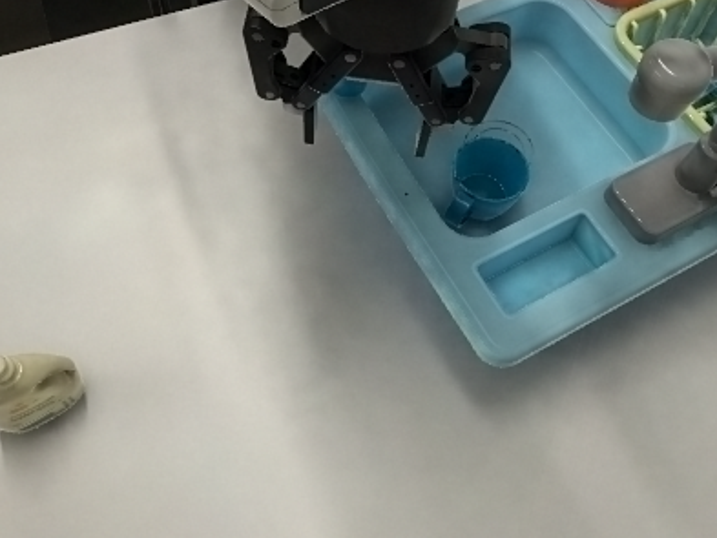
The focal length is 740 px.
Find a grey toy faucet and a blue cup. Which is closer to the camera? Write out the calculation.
Grey toy faucet: pixel (694, 175), depth ≈ 50.2 cm
Blue cup: pixel (477, 163), depth ≈ 59.2 cm
Comparison: 50.2 < 59.2
Answer: grey toy faucet
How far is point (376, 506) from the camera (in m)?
0.510
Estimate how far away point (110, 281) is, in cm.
58.8
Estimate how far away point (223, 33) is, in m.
0.725
